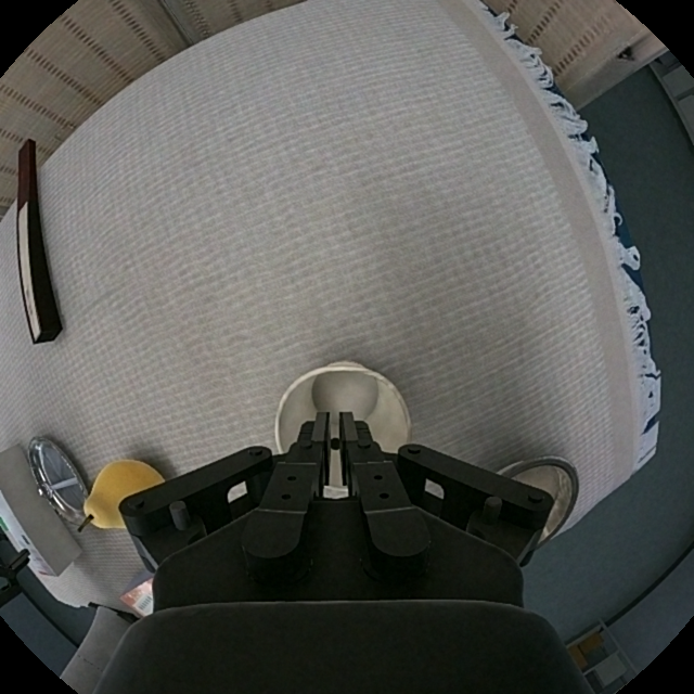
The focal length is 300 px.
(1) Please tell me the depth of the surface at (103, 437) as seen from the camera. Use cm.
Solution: The distance from the camera to the surface at (103, 437) is 25.0 cm.
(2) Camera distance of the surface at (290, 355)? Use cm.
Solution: From where the picture was taken, the surface at (290, 355) is about 23.8 cm away.
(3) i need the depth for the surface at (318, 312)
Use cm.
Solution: The depth of the surface at (318, 312) is 23.3 cm.
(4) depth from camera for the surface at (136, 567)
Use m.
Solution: Relative to the camera, the surface at (136, 567) sits at a depth of 0.281 m.
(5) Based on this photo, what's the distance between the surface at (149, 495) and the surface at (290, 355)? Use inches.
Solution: distance from the surface at (149, 495) to the surface at (290, 355) is roughly 6.8 in
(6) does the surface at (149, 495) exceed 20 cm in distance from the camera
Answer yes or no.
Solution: No
